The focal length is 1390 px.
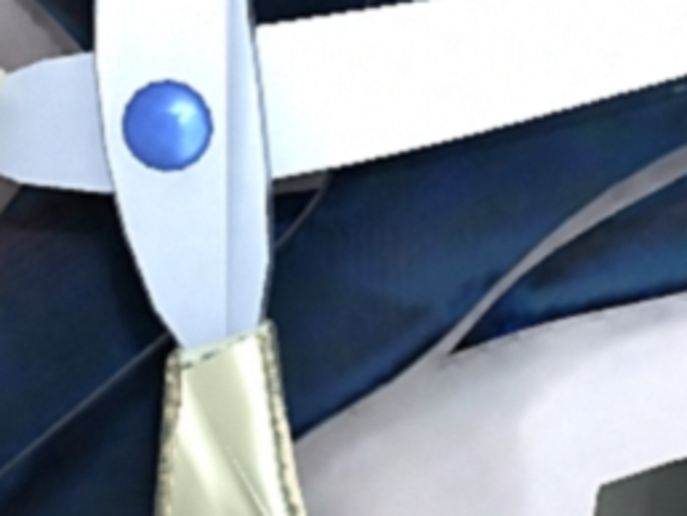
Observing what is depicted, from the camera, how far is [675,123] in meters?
0.159

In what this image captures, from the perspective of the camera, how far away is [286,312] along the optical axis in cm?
15.6

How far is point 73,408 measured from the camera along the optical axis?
6.39 inches

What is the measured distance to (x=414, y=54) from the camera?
15.1 cm

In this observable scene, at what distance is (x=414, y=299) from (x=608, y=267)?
1.04 inches

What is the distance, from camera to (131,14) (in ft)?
0.485

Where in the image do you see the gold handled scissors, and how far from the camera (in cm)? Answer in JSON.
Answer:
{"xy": [201, 254], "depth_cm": 14.8}

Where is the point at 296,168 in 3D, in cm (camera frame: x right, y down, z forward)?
(-0.5, -0.9, 15.1)

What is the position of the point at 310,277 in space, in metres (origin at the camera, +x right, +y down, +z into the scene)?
(-0.004, 0.002, 0.156)

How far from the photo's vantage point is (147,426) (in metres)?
0.155

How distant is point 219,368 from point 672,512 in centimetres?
6.9

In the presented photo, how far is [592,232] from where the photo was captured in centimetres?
16.8

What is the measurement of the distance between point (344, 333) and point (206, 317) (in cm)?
1.7

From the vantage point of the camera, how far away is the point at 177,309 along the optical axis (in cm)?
14.8

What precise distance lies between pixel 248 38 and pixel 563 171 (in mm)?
38
